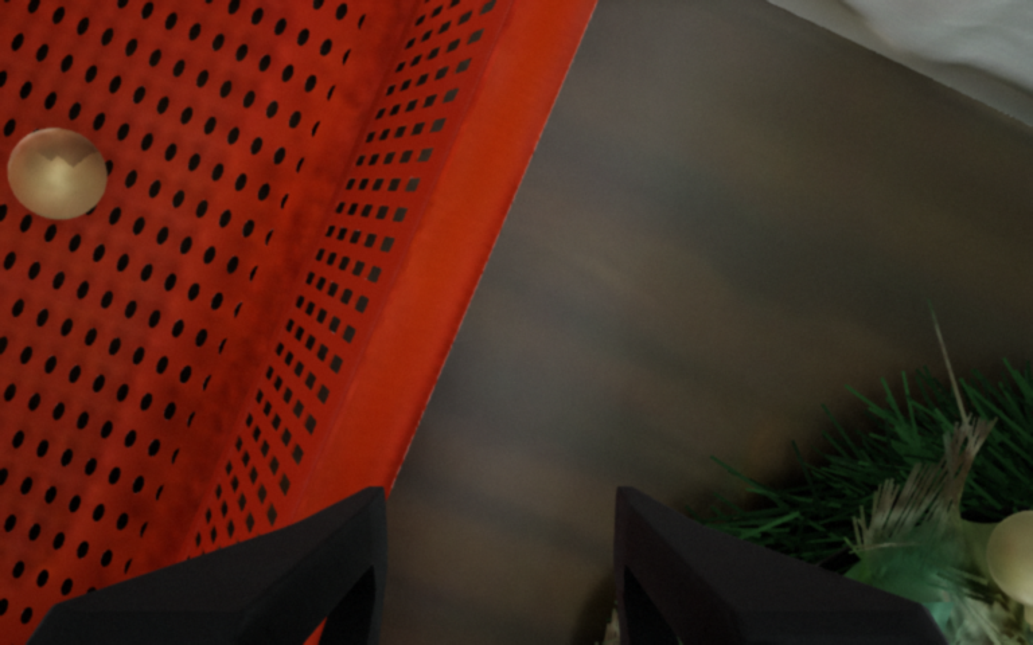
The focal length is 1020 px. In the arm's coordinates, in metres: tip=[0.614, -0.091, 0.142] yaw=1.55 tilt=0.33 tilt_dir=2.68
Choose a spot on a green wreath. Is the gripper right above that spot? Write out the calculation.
Green wreath: at (955, 565)
Going straight down, the gripper lands at: (437, 395)
Error right in the image: about 0.129 m
Error up in the image: about -0.035 m
Image right, in the arm's axes = (cos(yaw), sin(yaw)) = (cos(1.55), sin(1.55)) = (0.021, 1.000)
Image up, in the arm's axes = (-sin(yaw), cos(yaw)) = (-1.000, 0.021)
Move = error right * image right + error up * image up = 0.129 * (0.021, 1.000) + (-0.035) * (-1.000, 0.021) = (0.038, 0.128) m
Target = tip + move = (0.614, -0.091) + (0.038, 0.128) = (0.652, 0.037) m
Length of the move = sqrt(0.038^2 + 0.128^2) = 0.134 m
Lined up (within 0.02 m)? 0.134 >= 0.02, so no
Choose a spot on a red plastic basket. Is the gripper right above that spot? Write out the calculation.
Red plastic basket: at (398, 350)
Going straight down, the gripper lands at: (437, 395)
Error right in the image: about -0.016 m
Error up in the image: about 0.025 m
Image right, in the arm's axes = (cos(yaw), sin(yaw)) = (cos(1.55), sin(1.55)) = (0.021, 1.000)
Image up, in the arm's axes = (-sin(yaw), cos(yaw)) = (-1.000, 0.021)
Move = error right * image right + error up * image up = -0.016 * (0.021, 1.000) + 0.025 * (-1.000, 0.021) = (-0.025, -0.015) m
Target = tip + move = (0.614, -0.091) + (-0.025, -0.015) = (0.589, -0.106) m
Length of the move = sqrt((-0.025)^2 + (-0.015)^2) = 0.029 m
Lined up (within 0.02 m)? 0.029 >= 0.02, so no
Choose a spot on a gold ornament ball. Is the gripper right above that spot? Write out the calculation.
Gold ornament ball: at (57, 164)
Going straight down, the gripper lands at: (437, 395)
Error right in the image: about -0.100 m
Error up in the image: about 0.067 m
Image right, in the arm's axes = (cos(yaw), sin(yaw)) = (cos(1.55), sin(1.55)) = (0.021, 1.000)
Image up, in the arm's axes = (-sin(yaw), cos(yaw)) = (-1.000, 0.021)
Move = error right * image right + error up * image up = -0.100 * (0.021, 1.000) + 0.067 * (-1.000, 0.021) = (-0.069, -0.099) m
Target = tip + move = (0.614, -0.091) + (-0.069, -0.099) = (0.545, -0.190) m
Length of the move = sqrt((-0.069)^2 + (-0.099)^2) = 0.121 m
Lined up (within 0.02 m)? 0.121 >= 0.02, so no
